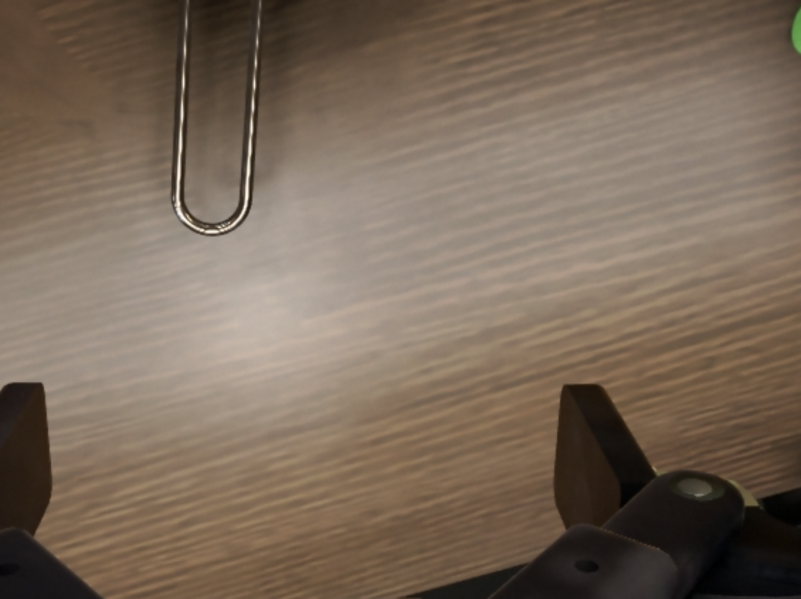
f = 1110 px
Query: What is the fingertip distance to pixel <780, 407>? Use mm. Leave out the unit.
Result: 226
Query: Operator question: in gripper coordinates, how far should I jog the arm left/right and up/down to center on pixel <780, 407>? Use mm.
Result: right by 154; down by 67
